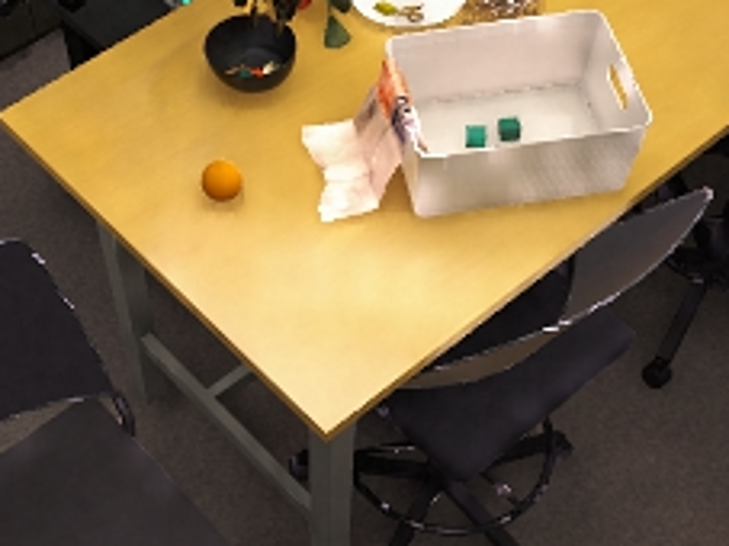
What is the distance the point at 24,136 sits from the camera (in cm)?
216.0

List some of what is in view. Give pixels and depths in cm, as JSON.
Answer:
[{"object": "black bowl", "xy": [255, 43], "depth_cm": 230.8}, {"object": "pink cloth", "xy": [361, 171], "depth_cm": 211.3}, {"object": "white plastic bin", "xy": [566, 97], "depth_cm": 224.4}]

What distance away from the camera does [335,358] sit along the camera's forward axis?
74.16 inches

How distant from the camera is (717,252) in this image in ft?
10.145

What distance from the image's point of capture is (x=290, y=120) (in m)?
2.199

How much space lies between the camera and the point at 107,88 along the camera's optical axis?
2.241 meters

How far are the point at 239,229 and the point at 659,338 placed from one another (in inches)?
58.85

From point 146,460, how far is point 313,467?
36.1 centimetres

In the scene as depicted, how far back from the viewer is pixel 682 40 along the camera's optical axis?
234.7 centimetres

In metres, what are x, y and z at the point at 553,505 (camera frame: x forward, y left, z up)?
(2.858, -0.440, -0.545)

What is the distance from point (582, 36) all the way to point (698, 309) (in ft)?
4.085

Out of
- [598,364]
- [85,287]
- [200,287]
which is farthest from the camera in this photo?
[85,287]

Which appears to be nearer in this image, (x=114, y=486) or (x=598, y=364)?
(x=114, y=486)

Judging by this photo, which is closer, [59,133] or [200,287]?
[200,287]

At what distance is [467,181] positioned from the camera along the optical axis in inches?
78.90

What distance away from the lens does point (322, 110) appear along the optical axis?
7.271 feet

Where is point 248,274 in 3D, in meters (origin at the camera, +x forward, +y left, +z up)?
(1.980, 0.190, -0.002)

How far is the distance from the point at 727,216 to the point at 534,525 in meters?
0.869
